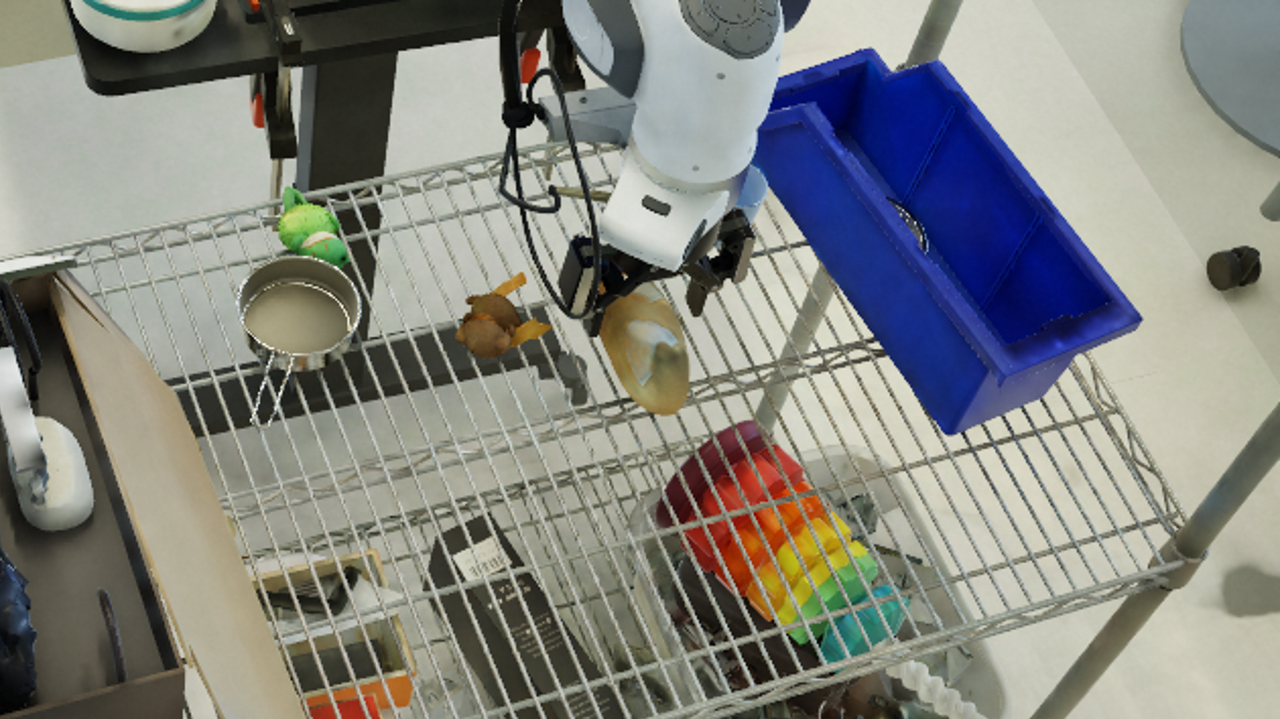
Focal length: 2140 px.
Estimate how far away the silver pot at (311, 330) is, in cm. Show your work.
True size ~ 8.2 cm
Edges: (248, 345), (353, 332)
Size in the image = sqrt((353 - 248)**2 + (345 - 332)**2) = 106 px
Depth = focal length * true size / size in the image = 2140 * 8.2 / 106 = 165.5 cm
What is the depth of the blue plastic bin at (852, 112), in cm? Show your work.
True size ~ 34.0 cm
Edges: (818, 65), (1052, 387)
Size in the image = sqrt((1052 - 818)**2 + (387 - 65)**2) = 398 px
Depth = focal length * true size / size in the image = 2140 * 34.0 / 398 = 182.8 cm
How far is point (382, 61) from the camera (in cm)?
196.8
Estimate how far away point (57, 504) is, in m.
1.356
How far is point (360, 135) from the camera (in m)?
2.047
